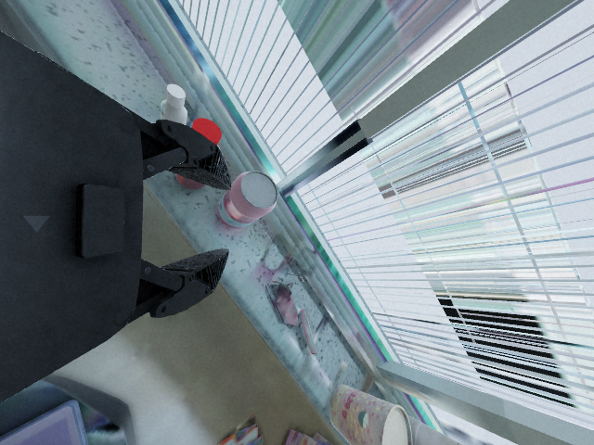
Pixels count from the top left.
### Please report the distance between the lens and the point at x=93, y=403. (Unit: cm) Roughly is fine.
26 cm

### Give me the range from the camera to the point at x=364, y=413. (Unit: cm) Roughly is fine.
29 cm

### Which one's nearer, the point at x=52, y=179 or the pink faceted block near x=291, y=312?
the point at x=52, y=179

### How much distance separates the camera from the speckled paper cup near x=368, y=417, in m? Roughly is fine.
0.29 m

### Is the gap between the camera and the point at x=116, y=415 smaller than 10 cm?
no

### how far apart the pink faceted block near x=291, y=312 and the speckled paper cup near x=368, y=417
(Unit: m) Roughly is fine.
0.20 m

